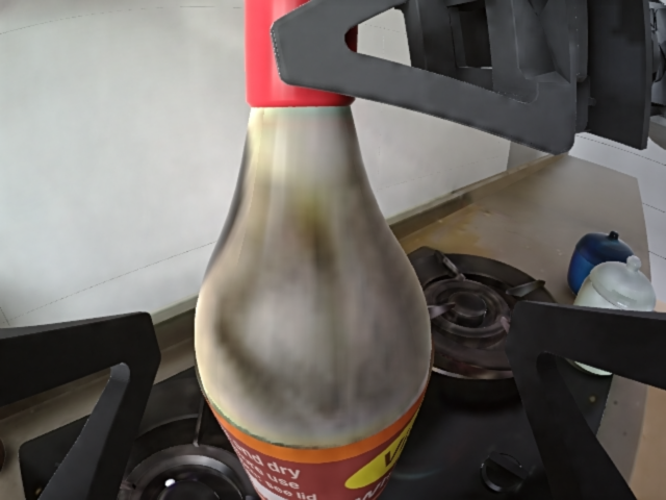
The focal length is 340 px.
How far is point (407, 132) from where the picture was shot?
2.009 ft

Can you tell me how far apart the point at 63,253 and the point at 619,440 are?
2.153ft

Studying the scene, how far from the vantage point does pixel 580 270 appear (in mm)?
479

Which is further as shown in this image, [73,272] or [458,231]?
[458,231]

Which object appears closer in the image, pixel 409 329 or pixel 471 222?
pixel 409 329

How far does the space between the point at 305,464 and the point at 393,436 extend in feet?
0.098

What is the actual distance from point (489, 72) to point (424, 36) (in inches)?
1.07

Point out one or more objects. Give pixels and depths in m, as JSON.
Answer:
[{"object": "red capped bottle", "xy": [318, 316], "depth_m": 0.082}]

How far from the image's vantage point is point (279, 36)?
61mm

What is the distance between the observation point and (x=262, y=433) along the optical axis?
0.292 ft

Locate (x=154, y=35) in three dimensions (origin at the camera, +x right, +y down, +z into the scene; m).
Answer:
(-0.185, -0.222, 0.270)

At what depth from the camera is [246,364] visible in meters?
0.085

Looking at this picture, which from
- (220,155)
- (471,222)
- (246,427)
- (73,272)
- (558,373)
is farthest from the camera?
(471,222)

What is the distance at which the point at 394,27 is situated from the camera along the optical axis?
489 millimetres

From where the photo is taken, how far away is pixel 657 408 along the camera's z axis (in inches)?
36.27

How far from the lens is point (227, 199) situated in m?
0.412

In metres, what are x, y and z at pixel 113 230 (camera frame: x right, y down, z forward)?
(-0.241, -0.021, 0.321)
